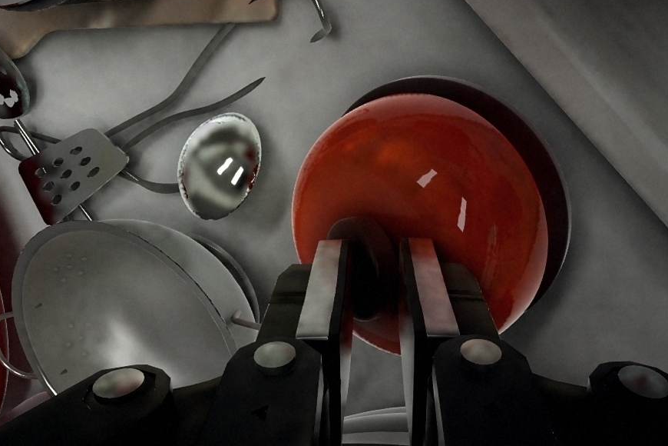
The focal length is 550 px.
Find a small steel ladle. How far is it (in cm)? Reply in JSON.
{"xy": [233, 143], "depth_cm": 17.1}
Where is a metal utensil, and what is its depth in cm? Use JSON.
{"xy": [91, 144], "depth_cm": 20.0}
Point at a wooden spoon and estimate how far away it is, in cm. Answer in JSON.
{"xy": [10, 25], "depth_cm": 20.2}
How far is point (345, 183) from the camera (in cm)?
12.1
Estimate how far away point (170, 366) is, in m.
0.22
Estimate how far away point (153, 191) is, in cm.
20.6
